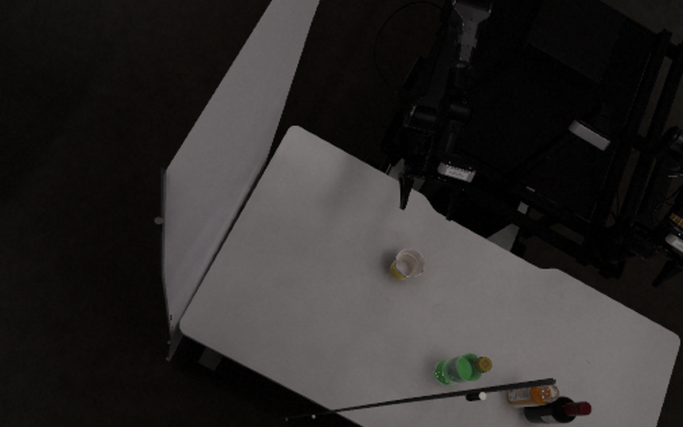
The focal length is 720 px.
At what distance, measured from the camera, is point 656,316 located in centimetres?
281.8

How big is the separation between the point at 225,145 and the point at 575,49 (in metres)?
1.406

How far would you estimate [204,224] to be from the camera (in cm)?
126.2

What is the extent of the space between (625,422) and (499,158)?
75.8 centimetres

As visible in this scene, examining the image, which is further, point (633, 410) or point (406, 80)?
point (406, 80)

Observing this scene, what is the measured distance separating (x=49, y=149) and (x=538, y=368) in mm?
1724

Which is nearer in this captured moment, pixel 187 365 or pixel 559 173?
pixel 559 173

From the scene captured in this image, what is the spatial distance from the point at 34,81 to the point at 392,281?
1.514m

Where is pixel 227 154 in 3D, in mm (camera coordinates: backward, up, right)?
(-1086, 88, -170)

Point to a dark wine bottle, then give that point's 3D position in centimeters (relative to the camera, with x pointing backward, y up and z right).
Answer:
(557,412), at (-164.0, -45.4, 49.2)

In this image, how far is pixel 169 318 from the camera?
1468mm

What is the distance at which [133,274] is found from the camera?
2397mm

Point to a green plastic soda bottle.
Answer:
[449,372]

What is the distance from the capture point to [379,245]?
1825 mm

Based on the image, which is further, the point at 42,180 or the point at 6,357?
the point at 42,180

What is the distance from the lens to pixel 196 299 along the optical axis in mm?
1680

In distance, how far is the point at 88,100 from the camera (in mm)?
2531

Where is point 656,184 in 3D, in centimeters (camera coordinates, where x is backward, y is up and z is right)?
(-184.6, 7.4, 80.2)

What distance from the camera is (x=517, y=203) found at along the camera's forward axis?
7.238ft
